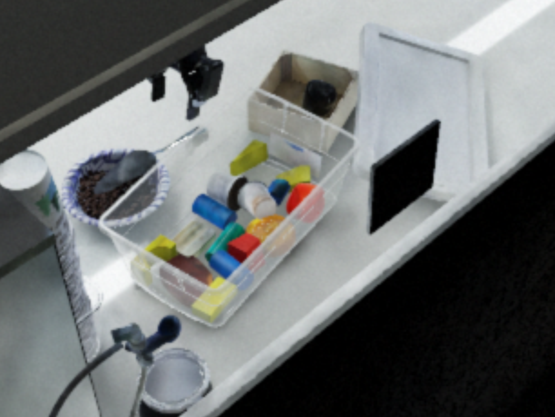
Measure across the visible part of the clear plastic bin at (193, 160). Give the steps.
Actual size ≈ 33.7 cm
Edges: (145, 288), (308, 112)
Size in pixels = √((308 - 145)² + (288 - 112)²) = 240 px
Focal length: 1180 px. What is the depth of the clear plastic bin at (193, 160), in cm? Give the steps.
Depth = focal length × actual size / size in pixels = 1180 × 33.7 / 240 = 165.7 cm
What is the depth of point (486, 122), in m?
1.868
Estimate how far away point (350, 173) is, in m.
1.768
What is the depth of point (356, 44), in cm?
198.3
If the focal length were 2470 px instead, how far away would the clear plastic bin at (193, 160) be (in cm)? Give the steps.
Depth = focal length × actual size / size in pixels = 2470 × 33.7 / 240 = 346.8 cm
